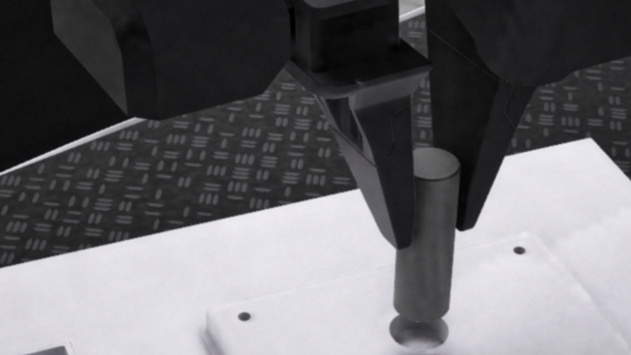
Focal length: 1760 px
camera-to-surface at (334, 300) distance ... 523 mm
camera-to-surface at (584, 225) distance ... 569 mm
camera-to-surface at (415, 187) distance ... 471 mm
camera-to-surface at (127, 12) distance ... 389 mm
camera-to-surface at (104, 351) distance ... 514 mm
